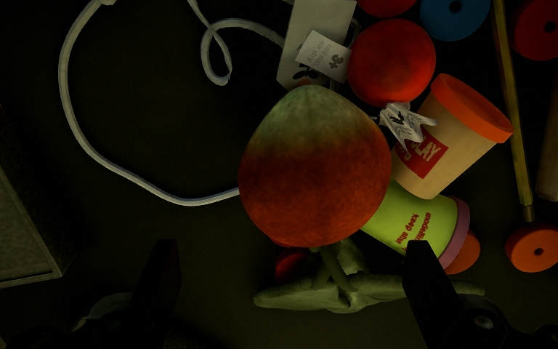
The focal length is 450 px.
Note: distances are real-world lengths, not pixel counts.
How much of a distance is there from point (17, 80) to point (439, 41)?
236mm

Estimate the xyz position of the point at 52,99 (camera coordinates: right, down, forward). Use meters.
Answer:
(-0.130, -0.043, 0.261)

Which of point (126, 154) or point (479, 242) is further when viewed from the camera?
point (479, 242)

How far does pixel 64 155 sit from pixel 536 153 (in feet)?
0.946

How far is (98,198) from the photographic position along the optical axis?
293 millimetres

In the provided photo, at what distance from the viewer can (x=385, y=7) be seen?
0.226 metres

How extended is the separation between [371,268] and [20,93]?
23.6cm

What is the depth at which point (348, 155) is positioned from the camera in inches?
7.86

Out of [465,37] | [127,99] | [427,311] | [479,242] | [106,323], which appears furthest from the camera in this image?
[479,242]

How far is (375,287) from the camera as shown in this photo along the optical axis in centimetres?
24.6

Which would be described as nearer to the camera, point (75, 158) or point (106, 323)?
point (106, 323)

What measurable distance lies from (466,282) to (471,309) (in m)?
0.141

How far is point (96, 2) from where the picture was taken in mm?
231

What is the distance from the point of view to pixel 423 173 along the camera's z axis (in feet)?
0.787

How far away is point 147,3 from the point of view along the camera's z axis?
0.777 feet

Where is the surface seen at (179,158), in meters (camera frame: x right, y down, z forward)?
(-0.061, -0.010, 0.279)

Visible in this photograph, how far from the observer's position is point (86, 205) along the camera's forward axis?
29.5 cm
